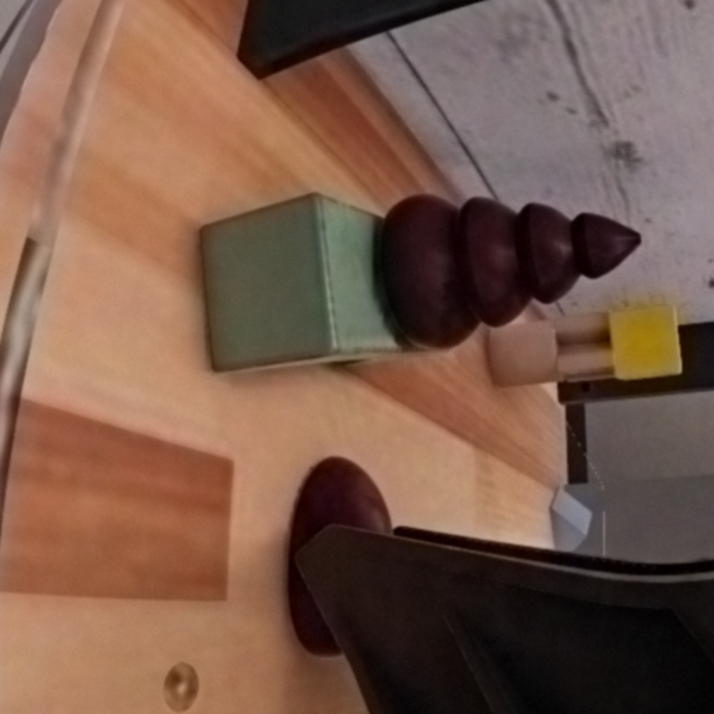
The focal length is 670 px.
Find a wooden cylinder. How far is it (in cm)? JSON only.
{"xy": [521, 349], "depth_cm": 28.8}
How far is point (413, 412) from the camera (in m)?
0.216
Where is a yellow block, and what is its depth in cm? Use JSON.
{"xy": [643, 329], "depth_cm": 26.7}
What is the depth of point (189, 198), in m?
0.125
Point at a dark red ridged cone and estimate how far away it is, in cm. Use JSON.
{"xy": [472, 276], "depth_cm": 12.5}
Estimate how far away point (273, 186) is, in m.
0.153
